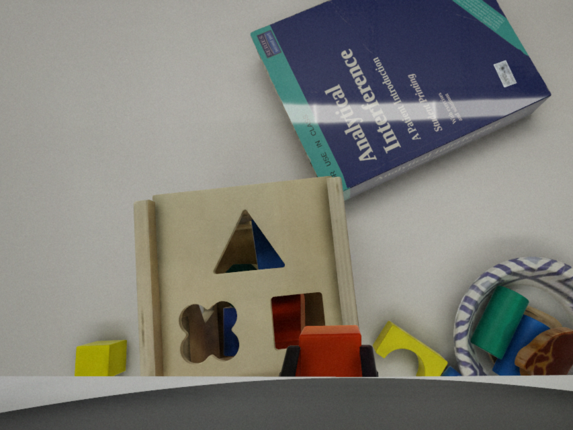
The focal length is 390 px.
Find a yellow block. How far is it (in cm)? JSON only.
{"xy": [397, 334], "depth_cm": 35.2}
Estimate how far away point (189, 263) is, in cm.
26.2
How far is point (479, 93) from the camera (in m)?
0.373
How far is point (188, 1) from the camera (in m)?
0.436
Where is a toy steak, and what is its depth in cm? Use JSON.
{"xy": [561, 352], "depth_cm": 34.5}
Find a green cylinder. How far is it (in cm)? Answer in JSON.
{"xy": [492, 320], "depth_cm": 34.9}
